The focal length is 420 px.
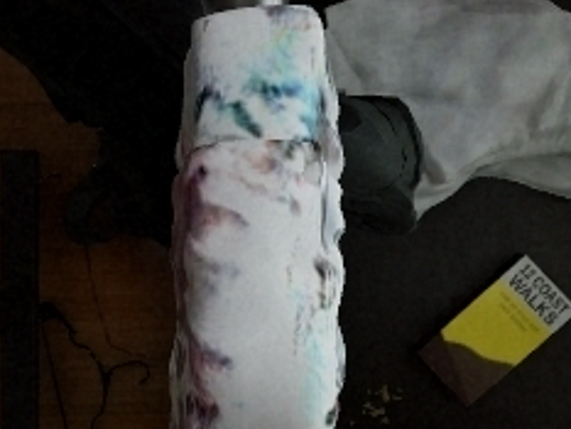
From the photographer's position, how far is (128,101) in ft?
1.450

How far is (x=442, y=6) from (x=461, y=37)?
0.167 feet

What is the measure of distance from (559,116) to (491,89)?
7.7 cm

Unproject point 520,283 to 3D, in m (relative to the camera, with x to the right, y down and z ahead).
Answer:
(0.268, 0.082, 0.532)

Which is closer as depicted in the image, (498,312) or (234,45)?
(234,45)

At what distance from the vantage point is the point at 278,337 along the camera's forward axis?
10.4cm

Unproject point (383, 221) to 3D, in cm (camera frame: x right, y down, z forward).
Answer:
(7.3, 0.6, 35.1)

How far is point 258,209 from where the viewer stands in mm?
103

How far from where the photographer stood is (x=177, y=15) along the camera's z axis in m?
0.201

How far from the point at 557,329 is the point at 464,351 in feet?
0.415

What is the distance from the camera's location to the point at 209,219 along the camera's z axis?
10.3 centimetres

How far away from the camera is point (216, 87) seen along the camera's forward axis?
0.345 ft

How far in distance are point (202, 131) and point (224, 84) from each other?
0.50 inches

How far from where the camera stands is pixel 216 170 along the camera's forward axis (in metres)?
0.102

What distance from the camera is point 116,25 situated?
0.260m

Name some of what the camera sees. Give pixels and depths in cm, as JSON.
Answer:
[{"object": "book", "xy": [488, 346], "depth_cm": 52.9}]
